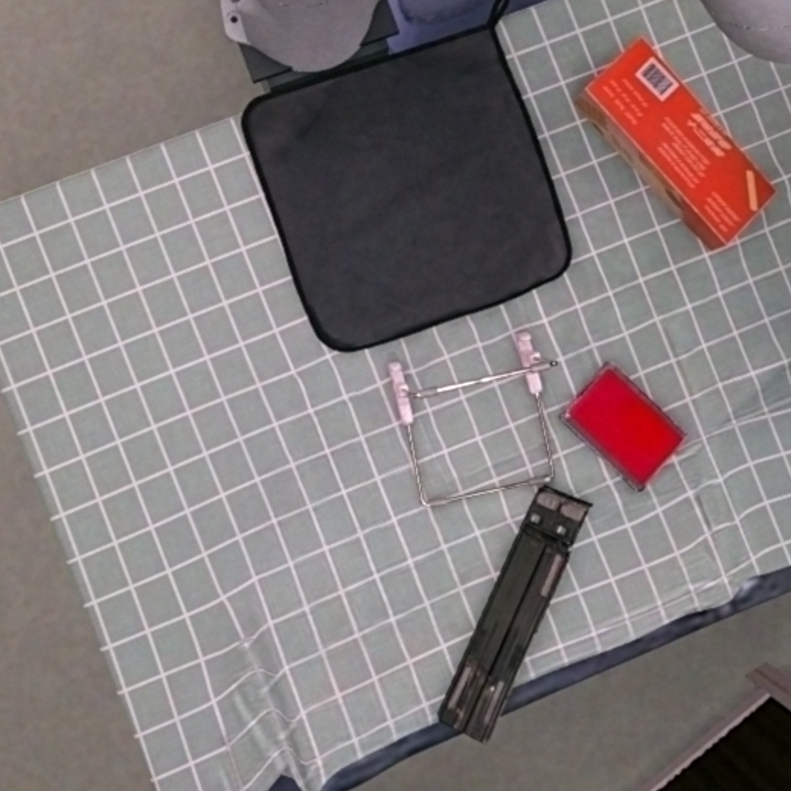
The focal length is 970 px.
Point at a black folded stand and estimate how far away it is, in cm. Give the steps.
Pixel: (540, 579)
Endpoints: (461, 731), (566, 494)
Apparent span = √((566 - 461)² + (731 - 494)²) = 259 px
True span ≈ 27.1 cm
Distance = focal length × true span / apparent span = 970 × 27.1 / 259 = 101.5 cm
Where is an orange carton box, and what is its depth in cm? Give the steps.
Pixel: (721, 171)
Endpoints: (606, 68), (748, 222)
Apparent span = √((748 - 606)² + (222 - 68)²) = 209 px
True span ≈ 22.3 cm
Distance = focal length × true span / apparent span = 970 × 22.3 / 209 = 103.5 cm
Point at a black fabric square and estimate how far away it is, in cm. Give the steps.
Pixel: (464, 197)
Endpoints: (274, 226), (537, 135)
Apparent span = √((537 - 274)² + (226 - 135)²) = 278 px
True span ≈ 30.4 cm
Distance = focal length × true span / apparent span = 970 × 30.4 / 278 = 106.1 cm
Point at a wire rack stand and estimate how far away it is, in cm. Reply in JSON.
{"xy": [404, 410], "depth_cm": 103.7}
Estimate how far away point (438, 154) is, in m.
1.059
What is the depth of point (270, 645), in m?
1.021
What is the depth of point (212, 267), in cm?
104.1
